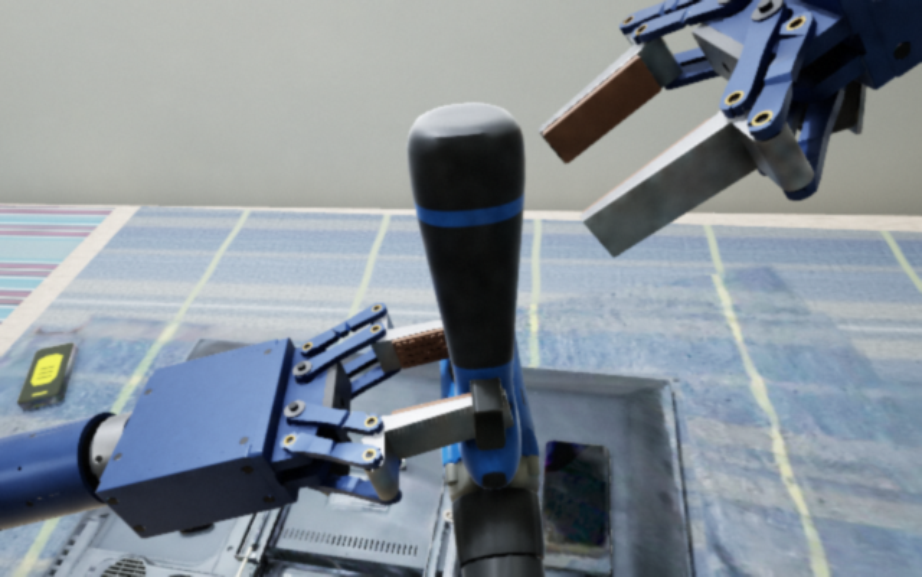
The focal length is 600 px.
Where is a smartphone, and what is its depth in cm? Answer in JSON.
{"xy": [584, 540], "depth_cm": 65.5}
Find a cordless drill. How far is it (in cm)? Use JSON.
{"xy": [483, 194], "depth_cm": 21.9}
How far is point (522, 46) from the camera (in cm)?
101.7
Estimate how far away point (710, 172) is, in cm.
20.3
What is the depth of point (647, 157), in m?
1.129
